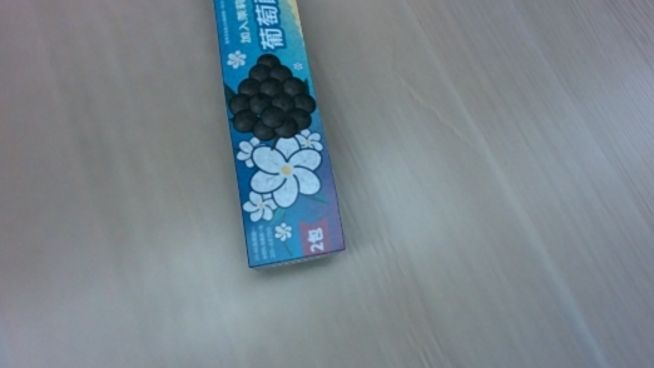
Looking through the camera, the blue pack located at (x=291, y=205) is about 8.6 inches away.
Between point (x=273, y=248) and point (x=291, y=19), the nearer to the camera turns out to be point (x=273, y=248).
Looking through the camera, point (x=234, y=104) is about 9.1 inches away.
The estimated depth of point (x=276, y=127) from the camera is 9.0 inches.
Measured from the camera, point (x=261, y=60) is 9.4 inches away.
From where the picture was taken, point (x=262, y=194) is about 8.6 inches away.
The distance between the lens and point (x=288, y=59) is 9.5 inches.
